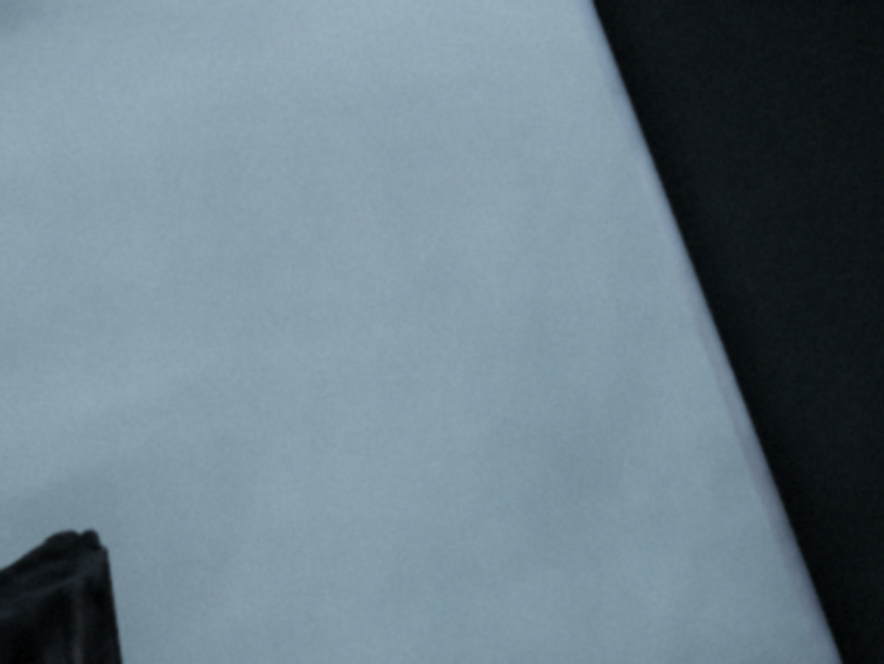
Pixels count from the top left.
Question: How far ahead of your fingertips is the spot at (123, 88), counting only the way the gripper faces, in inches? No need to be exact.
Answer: 4 in forward.

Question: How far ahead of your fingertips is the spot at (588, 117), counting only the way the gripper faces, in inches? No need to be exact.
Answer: 3 in forward.

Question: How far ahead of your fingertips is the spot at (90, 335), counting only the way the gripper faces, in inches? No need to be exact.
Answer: 3 in forward.

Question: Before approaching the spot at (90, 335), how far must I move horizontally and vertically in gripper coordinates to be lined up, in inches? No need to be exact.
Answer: It's 2 in left and 1 in down in the gripper's frame.

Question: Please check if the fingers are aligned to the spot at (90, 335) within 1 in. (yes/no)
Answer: No.

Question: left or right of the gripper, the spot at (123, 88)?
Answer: Left, that's it.

